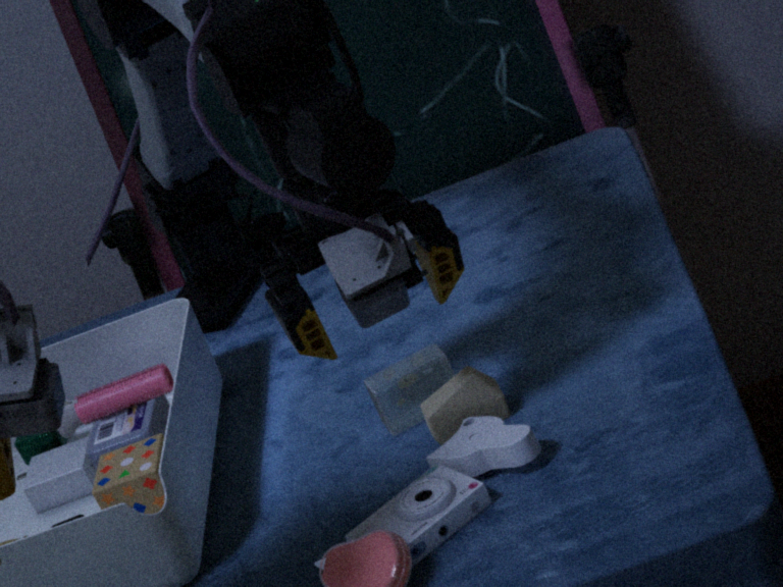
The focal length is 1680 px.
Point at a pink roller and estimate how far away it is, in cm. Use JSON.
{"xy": [100, 409], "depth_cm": 145.2}
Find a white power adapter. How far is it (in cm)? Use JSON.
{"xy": [48, 473], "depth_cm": 142.6}
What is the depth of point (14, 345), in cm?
99.3
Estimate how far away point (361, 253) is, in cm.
120.6
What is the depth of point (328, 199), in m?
1.156
